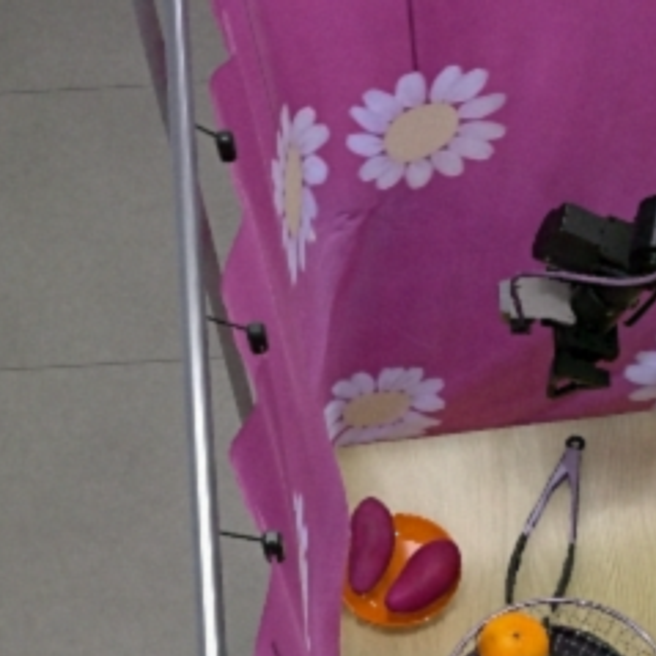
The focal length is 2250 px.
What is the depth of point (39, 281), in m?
3.855
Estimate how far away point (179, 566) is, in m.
3.575
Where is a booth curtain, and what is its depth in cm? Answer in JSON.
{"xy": [308, 605], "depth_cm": 212.9}
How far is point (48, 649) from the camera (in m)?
3.508
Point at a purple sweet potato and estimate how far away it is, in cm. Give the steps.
Position in the image: (432, 580)
Endpoints: (391, 611), (456, 546)
Apparent size = sqrt((456 - 391)^2 + (611 - 546)^2) = 92 px
Actual size ≈ 11.3 cm
Depth = focal length * actual size / apparent size = 2250 * 11.3 / 92 = 276.4 cm
